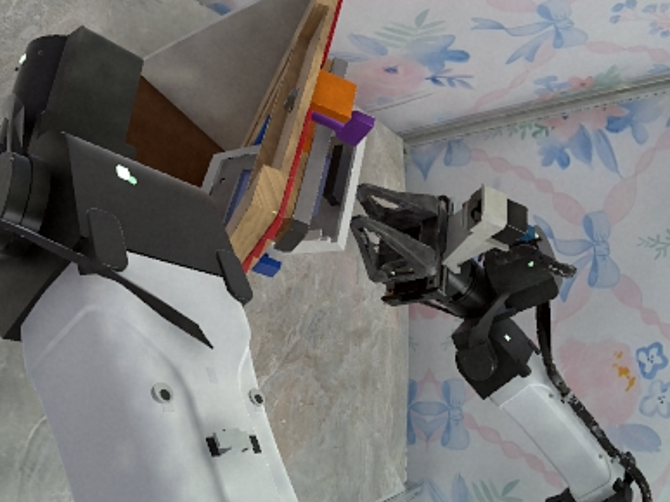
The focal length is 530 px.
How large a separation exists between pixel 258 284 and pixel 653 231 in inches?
27.20

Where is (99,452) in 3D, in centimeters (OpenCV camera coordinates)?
(-5.9, 5.3, 12.2)

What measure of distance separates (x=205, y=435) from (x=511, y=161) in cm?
99.4

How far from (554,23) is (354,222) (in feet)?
1.751

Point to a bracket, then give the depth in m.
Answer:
[326,99], 0.325 m

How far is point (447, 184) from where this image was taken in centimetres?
108.7

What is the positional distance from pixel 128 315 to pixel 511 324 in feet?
1.634

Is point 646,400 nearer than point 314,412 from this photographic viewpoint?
No

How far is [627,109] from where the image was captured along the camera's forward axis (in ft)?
2.921

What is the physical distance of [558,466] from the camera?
51.4 centimetres

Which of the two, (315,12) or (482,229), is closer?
(315,12)

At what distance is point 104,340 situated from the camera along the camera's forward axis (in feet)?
0.413

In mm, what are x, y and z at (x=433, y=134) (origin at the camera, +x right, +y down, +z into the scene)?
(211, -244, 1100)

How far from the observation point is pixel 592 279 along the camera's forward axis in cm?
89.2

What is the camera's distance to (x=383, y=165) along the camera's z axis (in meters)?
0.982

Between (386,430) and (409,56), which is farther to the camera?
(386,430)

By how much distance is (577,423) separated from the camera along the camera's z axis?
50.8 centimetres

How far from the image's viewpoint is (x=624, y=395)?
826mm
